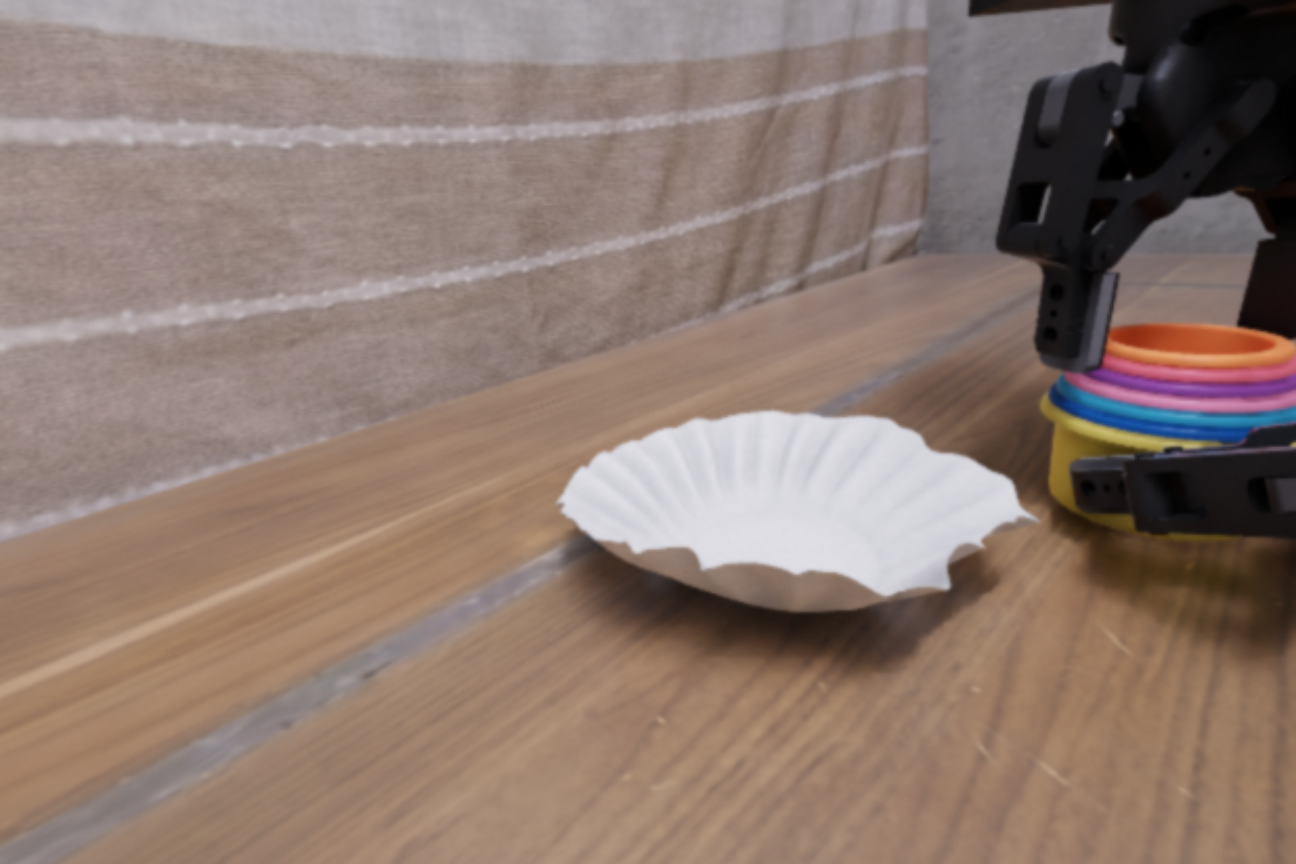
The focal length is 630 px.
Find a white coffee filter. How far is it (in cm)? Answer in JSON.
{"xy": [814, 521], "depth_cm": 28.9}
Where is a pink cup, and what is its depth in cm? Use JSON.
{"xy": [1290, 399], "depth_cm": 22.3}
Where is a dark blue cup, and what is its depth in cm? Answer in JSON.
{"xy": [1070, 407], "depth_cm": 26.2}
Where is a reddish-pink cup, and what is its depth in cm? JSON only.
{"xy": [1292, 363], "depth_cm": 22.7}
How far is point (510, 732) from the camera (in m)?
0.20
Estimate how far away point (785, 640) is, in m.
0.22
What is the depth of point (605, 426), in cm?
44.0
